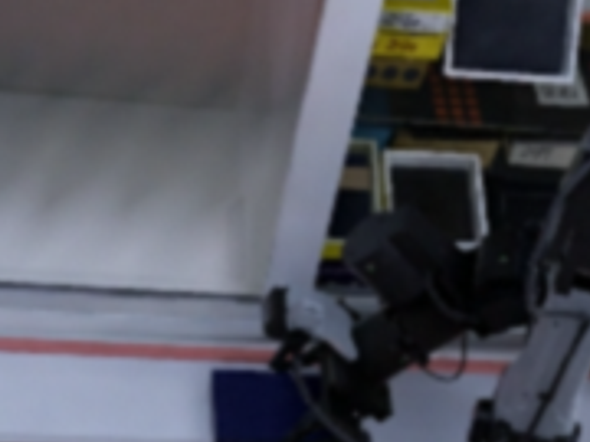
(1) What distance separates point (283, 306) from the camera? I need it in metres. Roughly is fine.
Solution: 1.3
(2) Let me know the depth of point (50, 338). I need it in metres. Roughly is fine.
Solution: 1.5
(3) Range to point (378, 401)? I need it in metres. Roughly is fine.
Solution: 1.4
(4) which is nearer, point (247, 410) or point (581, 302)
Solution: point (581, 302)
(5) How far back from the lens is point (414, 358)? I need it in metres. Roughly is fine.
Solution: 1.4
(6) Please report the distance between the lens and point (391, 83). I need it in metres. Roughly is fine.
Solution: 1.4
